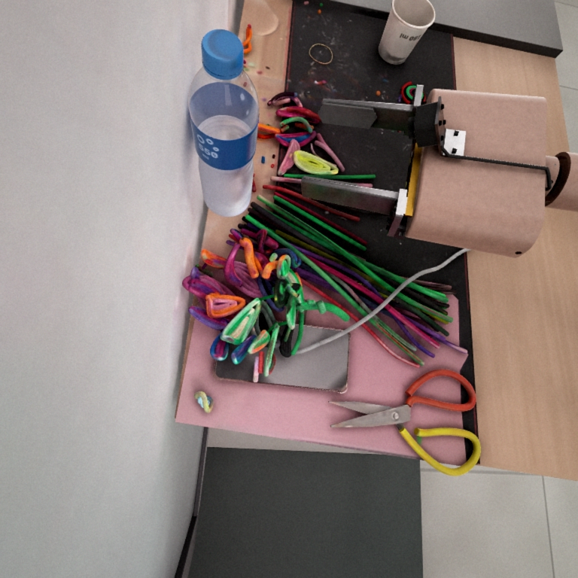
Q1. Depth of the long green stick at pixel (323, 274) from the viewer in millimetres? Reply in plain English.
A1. Looks like 412 mm.

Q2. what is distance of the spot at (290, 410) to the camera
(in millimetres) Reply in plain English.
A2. 399 mm, roughly.

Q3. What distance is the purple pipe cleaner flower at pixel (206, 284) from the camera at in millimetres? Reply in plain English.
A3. Approximately 380 mm.

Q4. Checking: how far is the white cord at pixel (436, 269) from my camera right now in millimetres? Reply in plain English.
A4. The depth is 436 mm.

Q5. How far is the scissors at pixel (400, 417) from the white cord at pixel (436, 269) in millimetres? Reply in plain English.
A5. Estimated: 193 mm.

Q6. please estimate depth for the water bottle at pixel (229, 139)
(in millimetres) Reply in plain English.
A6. Its depth is about 297 mm.

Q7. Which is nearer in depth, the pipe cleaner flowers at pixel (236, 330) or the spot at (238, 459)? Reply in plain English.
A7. The pipe cleaner flowers at pixel (236, 330) is closer.

